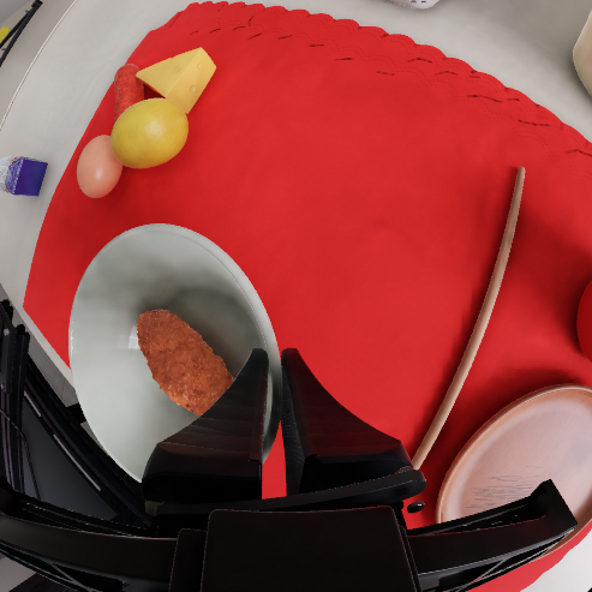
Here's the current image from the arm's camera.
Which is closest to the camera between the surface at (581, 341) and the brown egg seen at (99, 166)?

The surface at (581, 341) is closest.

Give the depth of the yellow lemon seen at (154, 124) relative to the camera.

It's about 17.1cm away.

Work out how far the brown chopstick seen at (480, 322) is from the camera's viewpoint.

The brown chopstick seen at (480, 322) sits about 15.5cm away.

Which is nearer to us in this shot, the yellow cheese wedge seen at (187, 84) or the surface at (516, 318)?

That's the surface at (516, 318).

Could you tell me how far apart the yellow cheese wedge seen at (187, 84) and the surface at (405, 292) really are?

I'd say 22.0cm.

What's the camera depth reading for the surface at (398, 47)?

I'd estimate 16.9cm.

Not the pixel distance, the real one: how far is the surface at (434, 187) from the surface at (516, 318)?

Somewhere around 9.3cm.

